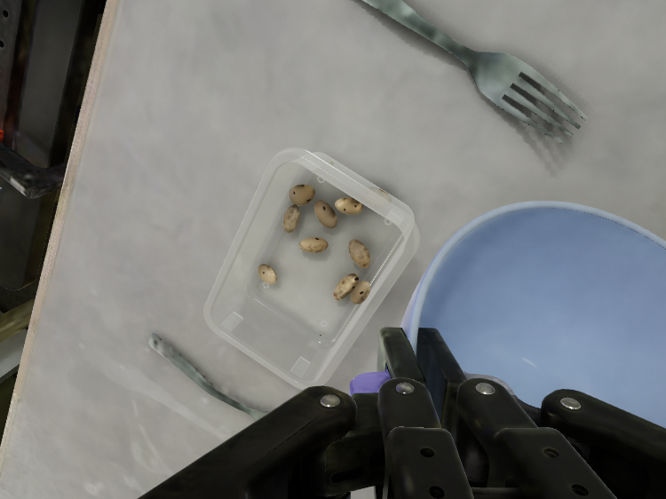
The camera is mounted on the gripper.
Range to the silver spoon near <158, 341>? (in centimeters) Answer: Around 46.2 cm
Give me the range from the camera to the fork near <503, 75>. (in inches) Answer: Around 11.6 in
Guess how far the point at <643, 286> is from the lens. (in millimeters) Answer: Around 218 mm
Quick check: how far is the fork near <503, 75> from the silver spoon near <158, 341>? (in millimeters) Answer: Around 356 mm
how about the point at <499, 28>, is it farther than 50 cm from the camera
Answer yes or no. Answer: No
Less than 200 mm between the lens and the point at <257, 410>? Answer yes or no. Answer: No
